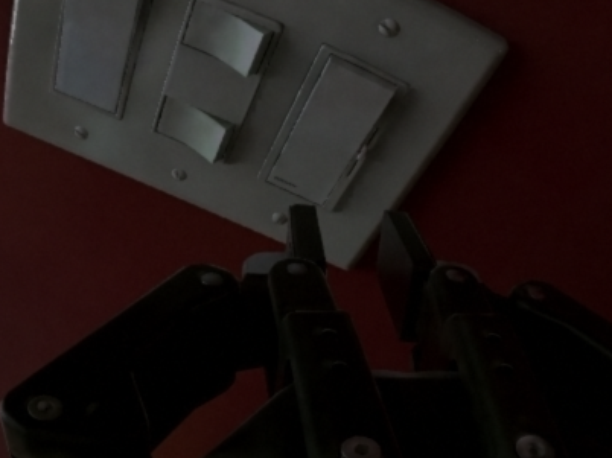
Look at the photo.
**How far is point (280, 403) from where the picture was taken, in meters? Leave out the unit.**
0.091

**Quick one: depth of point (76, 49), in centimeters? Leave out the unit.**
20.3

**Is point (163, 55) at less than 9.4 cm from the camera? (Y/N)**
N

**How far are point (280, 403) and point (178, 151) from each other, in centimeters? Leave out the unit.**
15.9

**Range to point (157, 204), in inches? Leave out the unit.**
10.4

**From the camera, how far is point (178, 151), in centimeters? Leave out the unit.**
23.1

